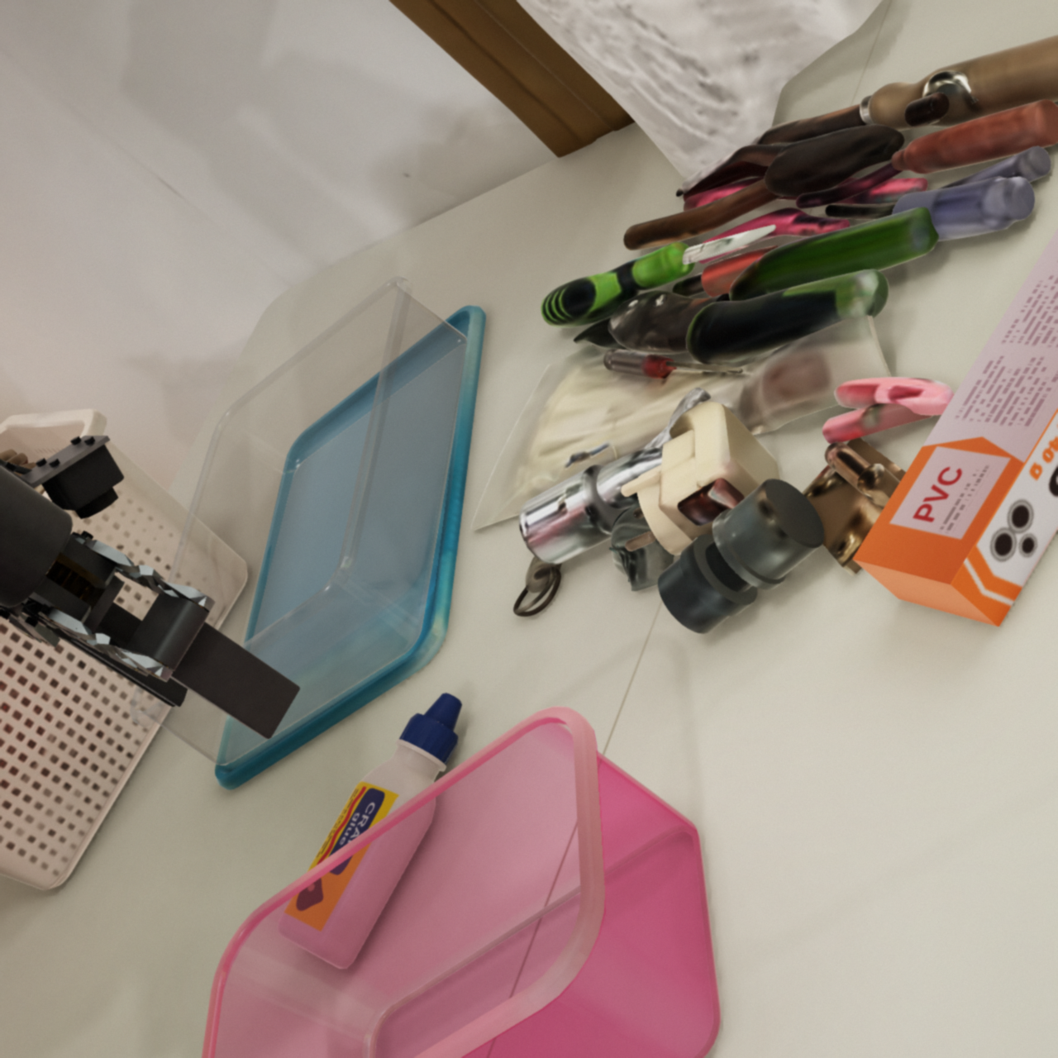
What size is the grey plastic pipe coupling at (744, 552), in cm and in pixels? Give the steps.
Real size ≈ 6.6 cm
Endpoints: (670, 612), (809, 501)
Size in the image = sqrt((809 - 670)^2 + (612 - 501)^2) = 178 px
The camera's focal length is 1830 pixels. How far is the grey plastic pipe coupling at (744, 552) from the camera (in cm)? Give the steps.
Depth = focal length * real size / size in the image = 1830 * 6.6 / 178 = 67.9 cm
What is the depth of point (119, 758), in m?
1.02
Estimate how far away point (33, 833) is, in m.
0.99
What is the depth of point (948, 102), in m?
0.74
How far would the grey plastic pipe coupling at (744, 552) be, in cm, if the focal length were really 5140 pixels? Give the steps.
Depth = focal length * real size / size in the image = 5140 * 6.6 / 178 = 190.6 cm
